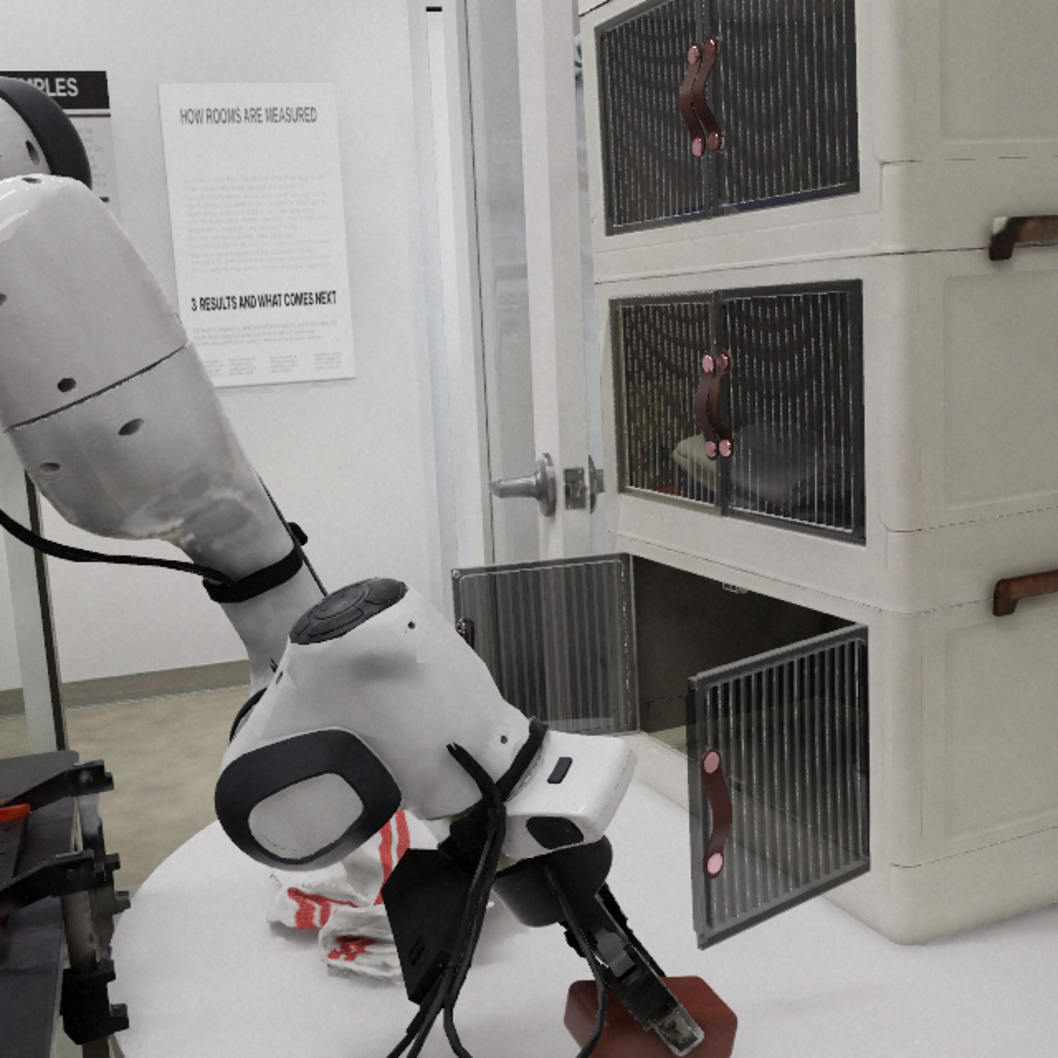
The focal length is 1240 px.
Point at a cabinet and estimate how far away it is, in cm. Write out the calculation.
Location: (865, 480)
Opposite edges: (891, 254), (909, 614)
Apparent size = sqrt((909 - 891)^2 + (614 - 254)^2) = 360 px
True size ≈ 26.4 cm
Distance = focal length * true size / apparent size = 1240 * 26.4 / 360 = 90.9 cm
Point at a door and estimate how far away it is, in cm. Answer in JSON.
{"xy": [543, 488], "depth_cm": 174.9}
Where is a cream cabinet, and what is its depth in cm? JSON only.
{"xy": [845, 772], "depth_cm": 97.1}
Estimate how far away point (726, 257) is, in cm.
107.1
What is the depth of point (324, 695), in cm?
68.2
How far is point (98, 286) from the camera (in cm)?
61.1
